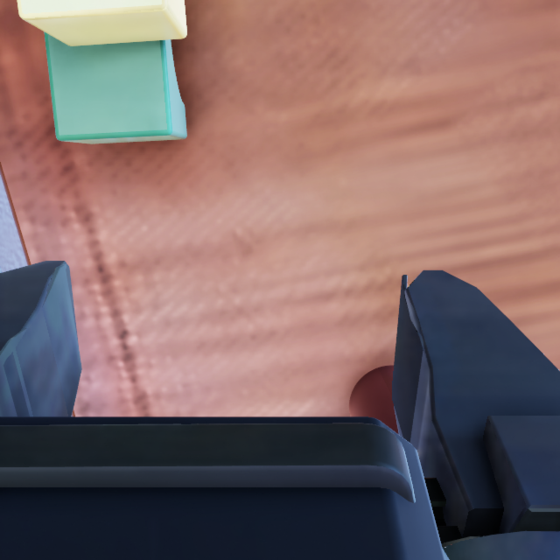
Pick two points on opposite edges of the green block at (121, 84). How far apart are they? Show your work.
Physical span ≈ 3.2 cm
Edges: (50, 88), (177, 82)
Apparent span = √((177 − 50)² + (88 − 82)²) = 127 px
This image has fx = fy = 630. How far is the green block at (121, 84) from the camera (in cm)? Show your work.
Depth = focal length × physical span ÷ apparent span = 630 × 3.2 ÷ 127 = 15.9 cm
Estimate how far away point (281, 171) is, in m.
0.190
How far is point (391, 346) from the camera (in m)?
0.200
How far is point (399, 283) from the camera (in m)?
0.196
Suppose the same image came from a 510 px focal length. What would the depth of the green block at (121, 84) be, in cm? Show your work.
Depth = focal length × physical span ÷ apparent span = 510 × 3.2 ÷ 127 = 12.9 cm
